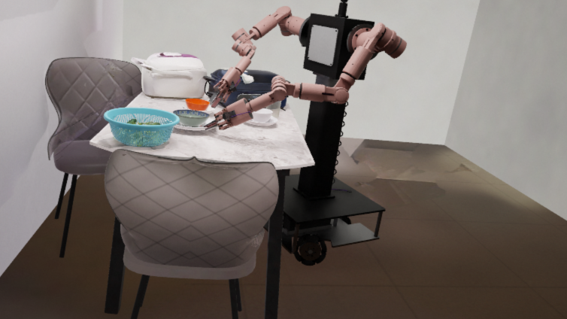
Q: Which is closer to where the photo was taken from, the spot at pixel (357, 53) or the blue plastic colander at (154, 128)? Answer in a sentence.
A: The blue plastic colander at (154, 128) is closest.
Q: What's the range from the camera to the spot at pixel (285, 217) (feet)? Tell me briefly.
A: Approximately 8.1 feet.
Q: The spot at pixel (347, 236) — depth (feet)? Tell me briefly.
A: 8.2 feet or so.
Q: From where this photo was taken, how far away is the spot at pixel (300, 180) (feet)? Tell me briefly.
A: About 8.4 feet from the camera.
